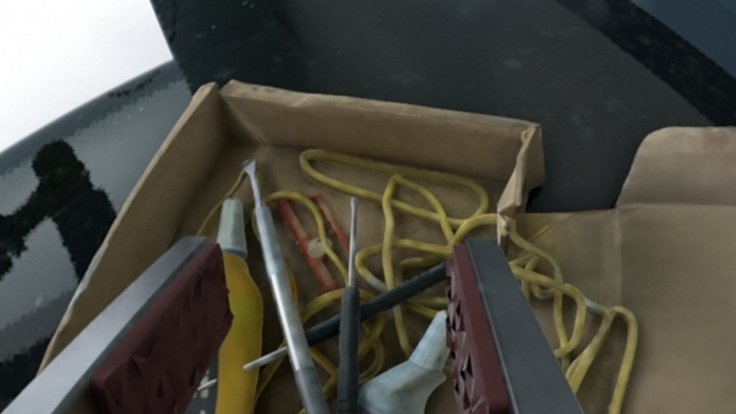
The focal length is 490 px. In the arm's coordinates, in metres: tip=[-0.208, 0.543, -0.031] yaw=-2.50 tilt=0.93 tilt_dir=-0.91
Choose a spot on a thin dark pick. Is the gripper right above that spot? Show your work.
Thin dark pick: pixel (348, 395)
Going straight down, the gripper lands at: (368, 377)
Offset right in the image: about -0.003 m
Offset up in the image: about -0.009 m
Image right, in the arm's axes = (cos(yaw), sin(yaw)) = (cos(-2.50), sin(-2.50)) = (-0.801, -0.598)
Image up, in the arm's axes = (-sin(yaw), cos(yaw)) = (0.598, -0.801)
Move = offset right * image right + offset up * image up = -0.003 * (-0.801, -0.598) + (-0.009) * (0.598, -0.801) = (-0.003, 0.009) m
Target = tip + move = (-0.208, 0.543) + (-0.003, 0.009) = (-0.211, 0.552) m
Distance to move = sqrt((-0.003)^2 + 0.009^2) = 0.009 m
Lined up (within 0.02 m)? 0.009 < 0.02, so yes
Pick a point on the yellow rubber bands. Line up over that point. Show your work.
Yellow rubber bands: pixel (461, 179)
Going straight down, the gripper lands at: (368, 377)
Offset right in the image: about 0.030 m
Offset up in the image: about 0.070 m
Image right, in the arm's axes = (cos(yaw), sin(yaw)) = (cos(-2.50), sin(-2.50)) = (-0.801, -0.598)
Image up, in the arm's axes = (-sin(yaw), cos(yaw)) = (0.598, -0.801)
Move = offset right * image right + offset up * image up = 0.030 * (-0.801, -0.598) + 0.070 * (0.598, -0.801) = (0.018, -0.074) m
Target = tip + move = (-0.208, 0.543) + (0.018, -0.074) = (-0.190, 0.469) m
Distance to move = sqrt(0.018^2 + (-0.074)^2) = 0.076 m
Lined up before moving (within 0.02 m)? 0.076 >= 0.02, so no
